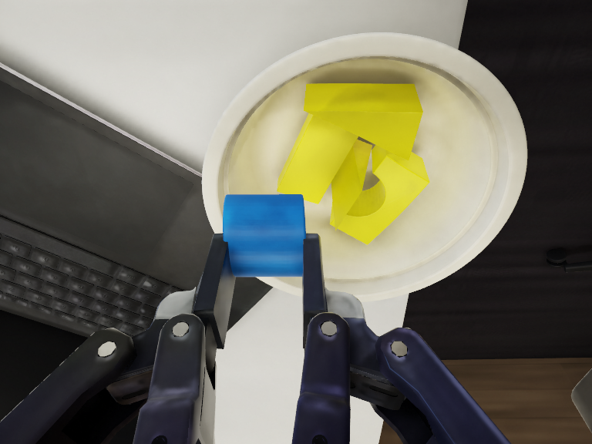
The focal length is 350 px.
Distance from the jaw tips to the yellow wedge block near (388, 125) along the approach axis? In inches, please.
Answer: 2.5 in.
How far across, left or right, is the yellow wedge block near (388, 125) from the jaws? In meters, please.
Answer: 0.058 m to the right.
